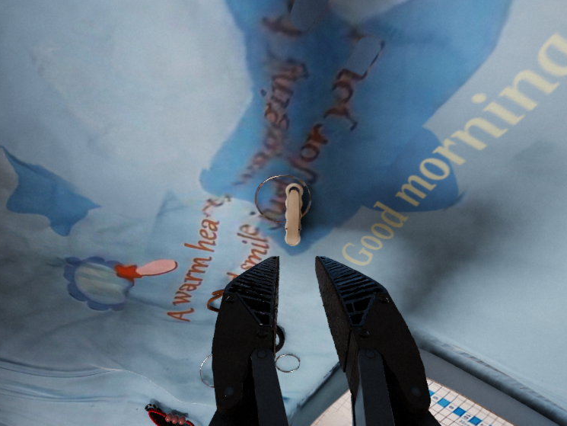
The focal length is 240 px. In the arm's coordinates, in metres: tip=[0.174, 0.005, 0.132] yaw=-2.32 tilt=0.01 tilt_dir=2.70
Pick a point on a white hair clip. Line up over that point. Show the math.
White hair clip: at (291, 205)
Spot straight below the gripper: (293, 236)
Gap right in the picture: about -0.003 m
Gap up in the picture: about 0.027 m
Picture right, in the arm's axes = (cos(yaw), sin(yaw)) = (cos(-2.32), sin(-2.32)) = (-0.681, -0.732)
Picture up, in the arm's axes = (-sin(yaw), cos(yaw)) = (0.732, -0.681)
Move = gap right * picture right + gap up * picture up = -0.003 * (-0.681, -0.732) + 0.027 * (0.732, -0.681) = (0.022, -0.016) m
Goal = tip + move = (0.174, 0.005) + (0.022, -0.016) = (0.196, -0.011) m
Length of the move = sqrt(0.022^2 + (-0.016)^2) = 0.027 m
Lined up before moving (within 0.02 m)? 0.027 >= 0.02, so no
